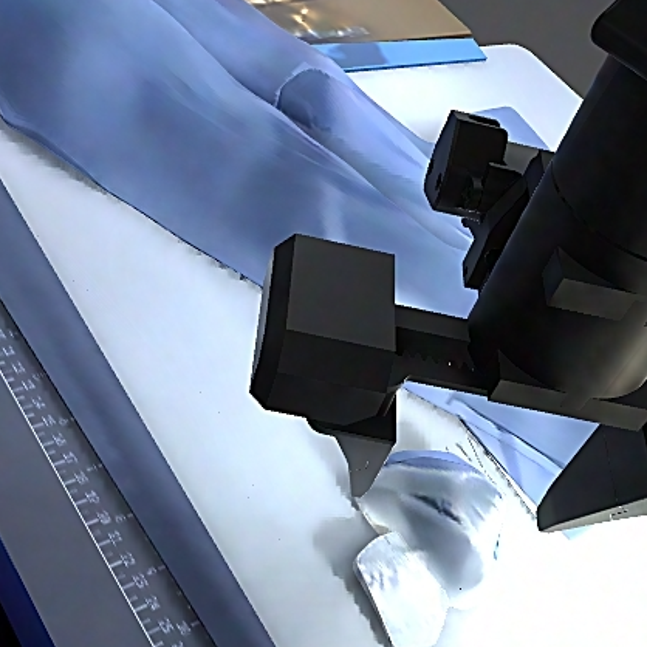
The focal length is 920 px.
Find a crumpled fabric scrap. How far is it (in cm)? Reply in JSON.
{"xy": [417, 573], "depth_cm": 37.7}
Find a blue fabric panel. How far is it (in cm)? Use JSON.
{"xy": [516, 468], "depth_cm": 42.9}
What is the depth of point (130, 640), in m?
0.33
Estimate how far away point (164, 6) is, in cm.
53.9
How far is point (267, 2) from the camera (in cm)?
63.1
